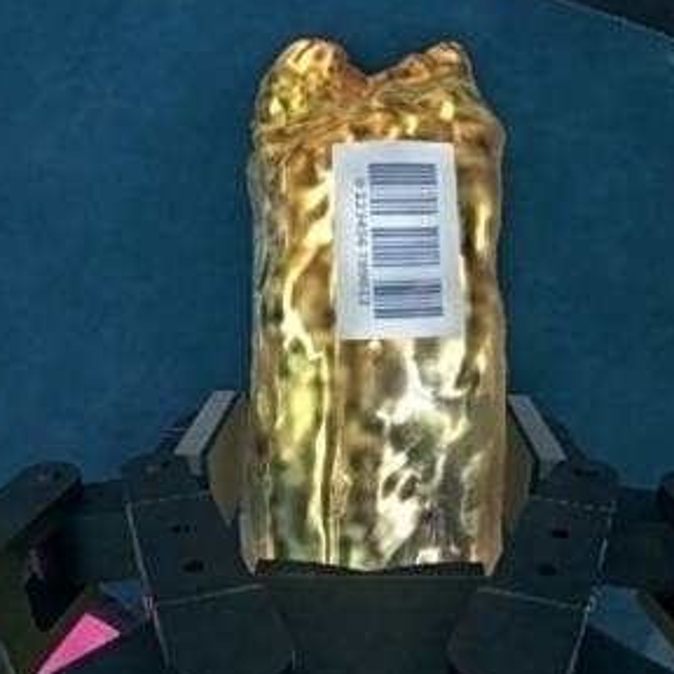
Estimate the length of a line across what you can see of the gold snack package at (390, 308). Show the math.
Real size: about 5.0 cm
Edges: (252, 306), (502, 310)
Size in pixels = sqrt((502 - 252)^2 + (310 - 306)^2) = 250 px
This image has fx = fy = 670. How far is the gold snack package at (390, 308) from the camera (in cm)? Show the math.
Depth = focal length * real size / size in pixels = 670 * 5.0 / 250 = 13.4 cm
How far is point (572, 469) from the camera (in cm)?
11.2
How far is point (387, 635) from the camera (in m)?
0.07
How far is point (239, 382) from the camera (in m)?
0.18
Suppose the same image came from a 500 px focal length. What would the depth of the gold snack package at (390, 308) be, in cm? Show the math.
Depth = focal length * real size / size in pixels = 500 * 5.0 / 250 = 10.0 cm
